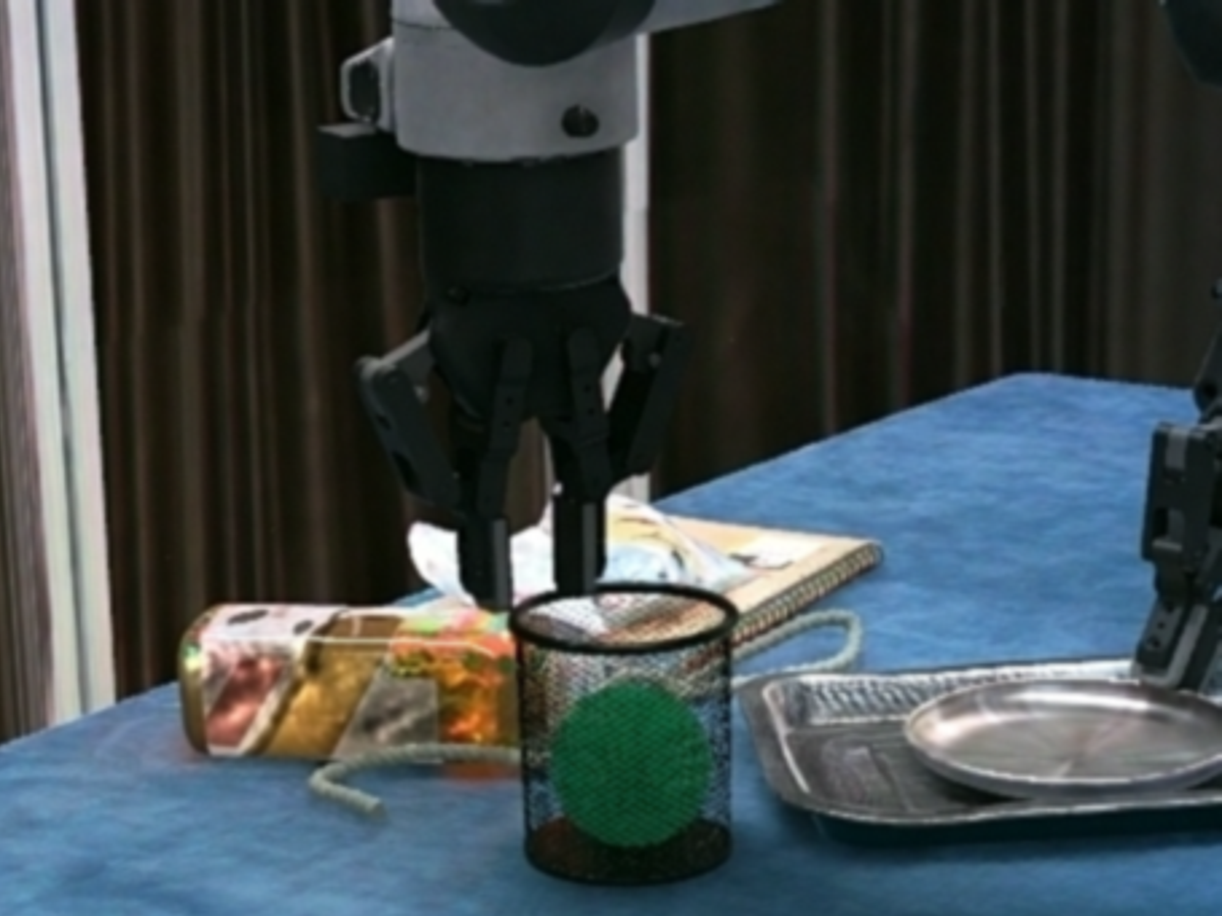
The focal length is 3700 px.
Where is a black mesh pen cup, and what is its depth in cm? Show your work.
Pixel: (616, 868)
Edge pixels: (518, 733), (730, 733)
Size in pixels = 730 - 518 = 212 px
True size ~ 8.1 cm
Depth = focal length * true size / size in pixels = 3700 * 8.1 / 212 = 141.4 cm
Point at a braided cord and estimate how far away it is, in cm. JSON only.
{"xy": [345, 796], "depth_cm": 150.8}
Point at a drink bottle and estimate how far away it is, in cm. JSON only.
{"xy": [363, 664], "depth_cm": 154.1}
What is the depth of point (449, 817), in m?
1.494
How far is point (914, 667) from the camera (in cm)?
166.1
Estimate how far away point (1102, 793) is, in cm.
145.2
